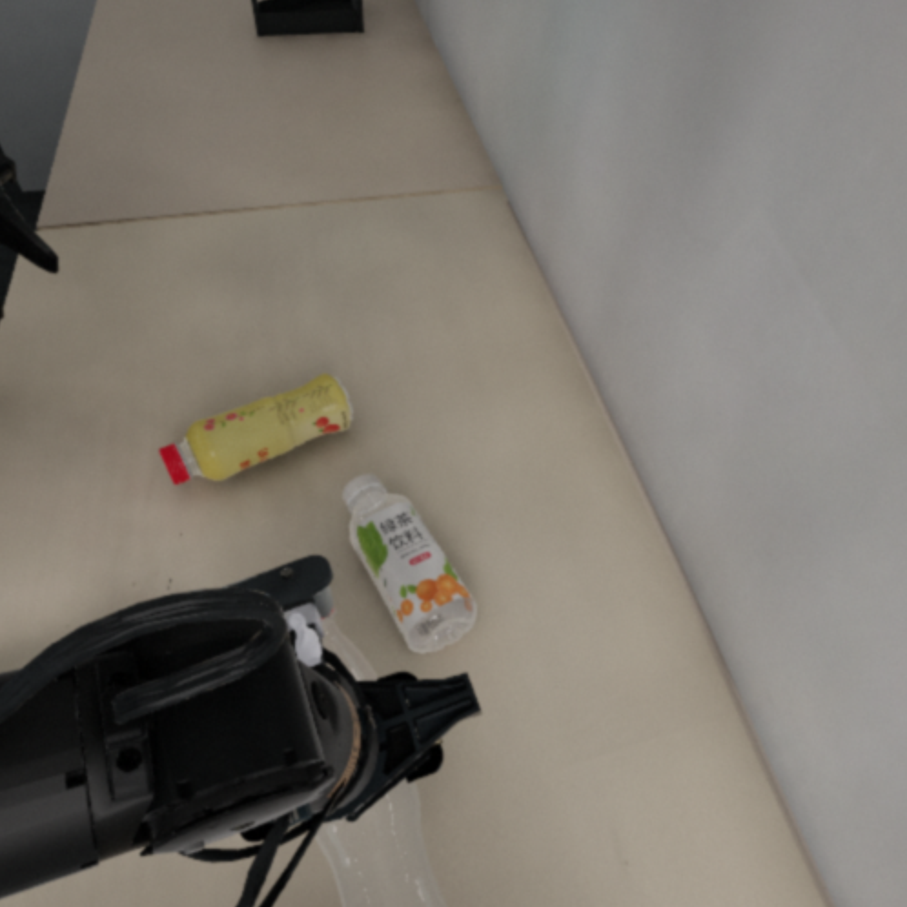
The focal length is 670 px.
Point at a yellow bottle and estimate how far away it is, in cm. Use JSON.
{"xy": [219, 436], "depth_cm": 64.7}
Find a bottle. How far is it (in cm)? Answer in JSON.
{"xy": [394, 549], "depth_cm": 57.8}
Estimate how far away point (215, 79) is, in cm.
122.9
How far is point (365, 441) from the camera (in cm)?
72.7
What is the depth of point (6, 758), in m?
0.162
